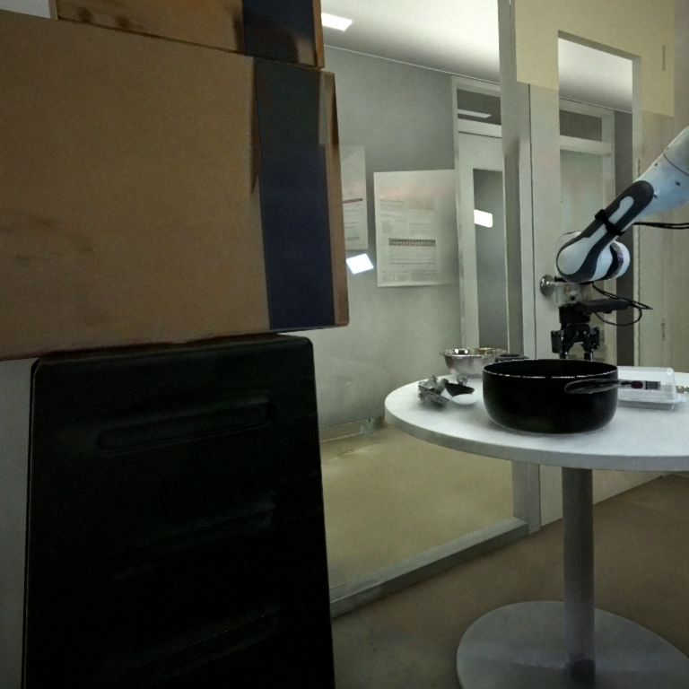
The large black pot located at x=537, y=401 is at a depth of 872 mm.
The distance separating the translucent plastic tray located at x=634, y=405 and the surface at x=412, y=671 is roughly 899 mm.
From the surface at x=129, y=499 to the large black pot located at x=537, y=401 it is 727 mm.
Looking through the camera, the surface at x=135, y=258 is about 879 mm away.
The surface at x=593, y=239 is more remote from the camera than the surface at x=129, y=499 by 243 mm.
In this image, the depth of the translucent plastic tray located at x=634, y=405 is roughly 1042 mm.
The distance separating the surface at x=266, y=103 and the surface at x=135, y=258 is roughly 403 mm.
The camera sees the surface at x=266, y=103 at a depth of 984 mm.
